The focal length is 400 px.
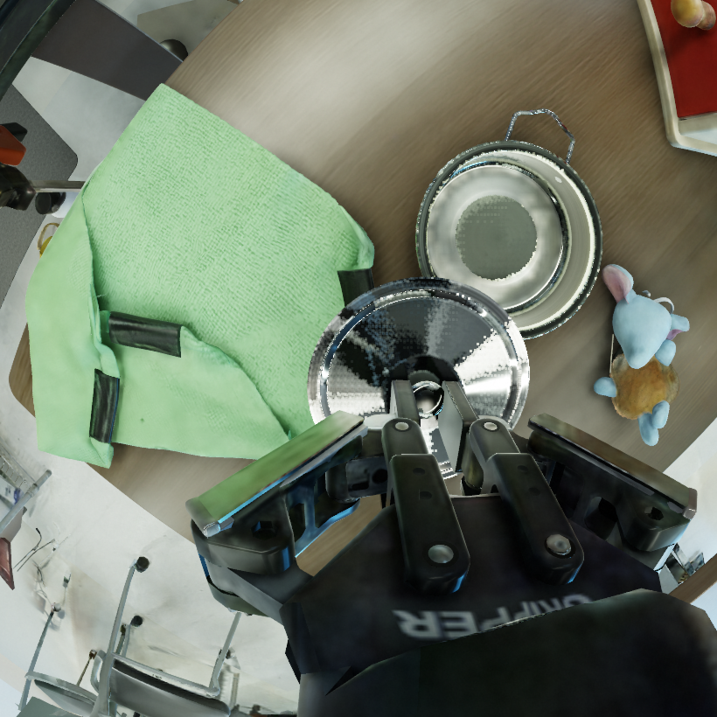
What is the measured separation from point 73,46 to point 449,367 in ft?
1.49

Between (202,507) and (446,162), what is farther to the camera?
(446,162)

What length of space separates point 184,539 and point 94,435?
1.21 meters

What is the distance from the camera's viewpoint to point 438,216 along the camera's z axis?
20.3cm

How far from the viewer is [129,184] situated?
0.19m

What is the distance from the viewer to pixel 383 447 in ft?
0.39

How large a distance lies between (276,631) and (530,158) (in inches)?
70.93

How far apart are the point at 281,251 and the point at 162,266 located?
71 millimetres

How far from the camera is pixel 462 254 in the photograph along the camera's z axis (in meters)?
0.21

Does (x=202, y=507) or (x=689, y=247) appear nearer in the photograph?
(x=202, y=507)

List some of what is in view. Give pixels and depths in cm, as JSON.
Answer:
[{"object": "silver pot", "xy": [532, 240], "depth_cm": 20.6}, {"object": "green towel", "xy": [212, 290], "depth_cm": 21.4}]

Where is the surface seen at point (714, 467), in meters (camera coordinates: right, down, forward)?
(1.430, 0.397, 1.127)

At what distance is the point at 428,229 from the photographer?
206 millimetres

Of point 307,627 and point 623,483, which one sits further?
point 623,483

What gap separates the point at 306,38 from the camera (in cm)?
16.9

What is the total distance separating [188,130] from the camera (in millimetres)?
183

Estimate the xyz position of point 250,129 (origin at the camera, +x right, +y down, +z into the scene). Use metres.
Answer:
(-0.056, -0.122, 0.186)

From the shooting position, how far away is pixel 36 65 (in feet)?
2.16
